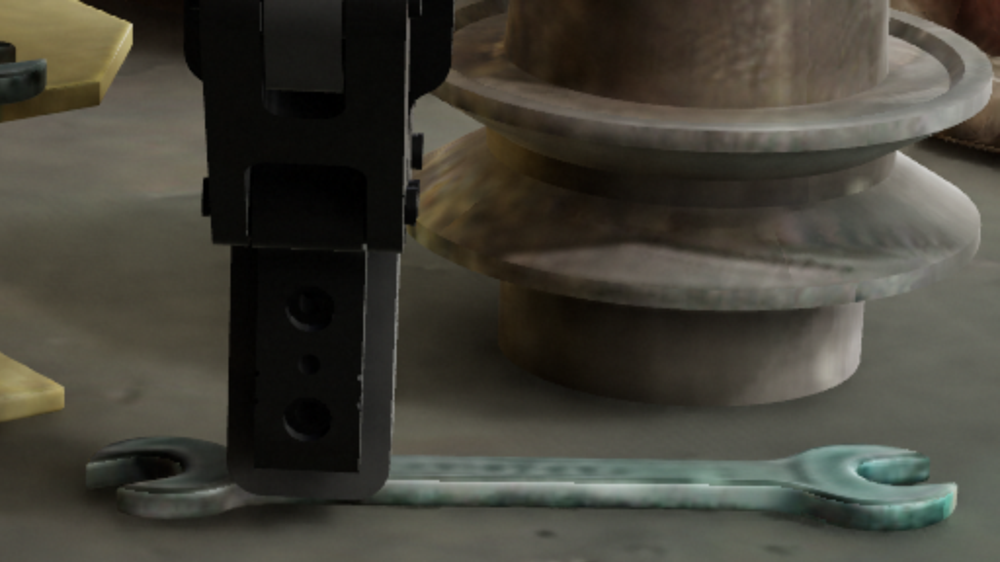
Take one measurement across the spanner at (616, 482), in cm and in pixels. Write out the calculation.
True span ≈ 12.0 cm
Opposite edges: (86, 473), (956, 489)
Span in pixels = √((956 − 86)² + (489 − 473)²) = 870 px
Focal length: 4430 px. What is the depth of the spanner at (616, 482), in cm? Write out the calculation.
Distance from the camera = focal length × true span ÷ span in pixels = 4430 × 12.0 ÷ 870 = 61.1 cm
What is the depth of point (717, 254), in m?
0.632
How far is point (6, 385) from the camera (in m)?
0.637
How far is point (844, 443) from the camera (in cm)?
62.5
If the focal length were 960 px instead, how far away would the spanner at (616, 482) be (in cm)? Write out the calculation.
Distance from the camera = focal length × true span ÷ span in pixels = 960 × 12.0 ÷ 870 = 13.2 cm
